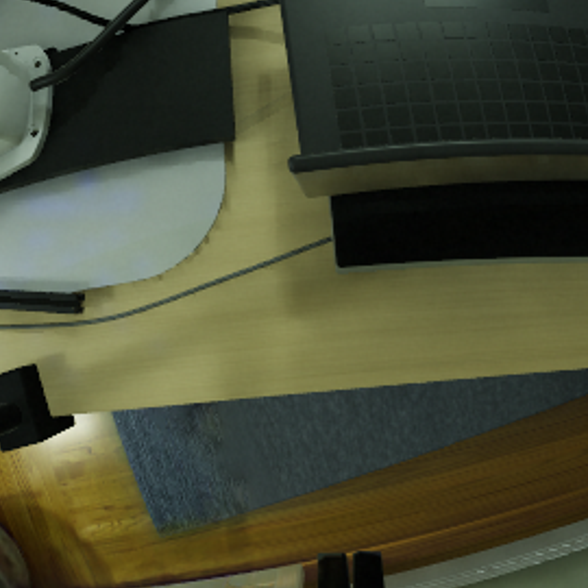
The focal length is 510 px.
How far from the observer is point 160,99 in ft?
1.53

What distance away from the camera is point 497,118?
1.196 feet

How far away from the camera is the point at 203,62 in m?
0.47

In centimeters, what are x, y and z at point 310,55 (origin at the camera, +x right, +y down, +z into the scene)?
(1.0, -18.9, 37.6)

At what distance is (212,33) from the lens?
1.531 feet

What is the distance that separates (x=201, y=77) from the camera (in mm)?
466

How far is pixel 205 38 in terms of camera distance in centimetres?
46.7

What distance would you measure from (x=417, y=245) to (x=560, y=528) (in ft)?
4.35

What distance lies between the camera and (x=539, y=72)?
36.4 centimetres

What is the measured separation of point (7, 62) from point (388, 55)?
1.190 feet

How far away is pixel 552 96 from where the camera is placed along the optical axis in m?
0.36

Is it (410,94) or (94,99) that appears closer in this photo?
(410,94)

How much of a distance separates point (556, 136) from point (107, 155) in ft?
1.30

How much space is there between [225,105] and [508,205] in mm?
267

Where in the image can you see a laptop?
[510,70]

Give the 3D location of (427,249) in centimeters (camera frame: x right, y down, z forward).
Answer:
(10.1, -3.6, 38.2)
